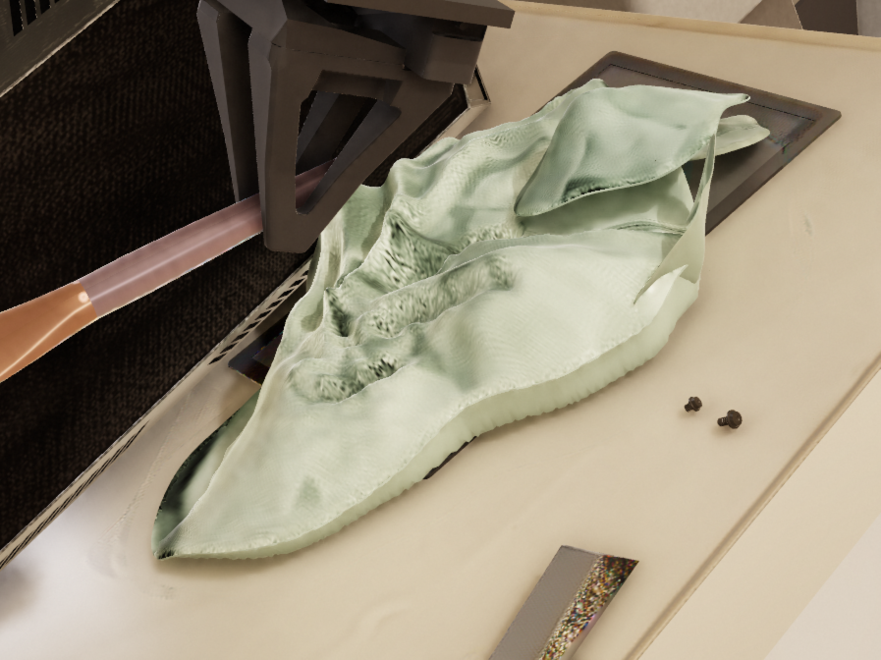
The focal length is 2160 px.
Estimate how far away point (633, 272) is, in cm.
81.1
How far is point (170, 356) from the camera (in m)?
0.89
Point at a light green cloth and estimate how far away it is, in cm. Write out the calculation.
Location: (473, 321)
Edges: (218, 427), (767, 129)
Size in pixels = sqrt((767 - 218)^2 + (427 - 129)^2) = 625 px
True size: about 25.8 cm
Depth = focal length * true size / size in pixels = 2160 * 25.8 / 625 = 89.2 cm
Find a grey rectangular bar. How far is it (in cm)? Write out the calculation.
Location: (529, 635)
Edges: (533, 590), (592, 629)
Size in pixels = sqrt((592 - 533)^2 + (629 - 590)^2) = 71 px
True size: about 2.4 cm
Depth = focal length * true size / size in pixels = 2160 * 2.4 / 71 = 73.0 cm
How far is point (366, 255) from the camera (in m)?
0.90
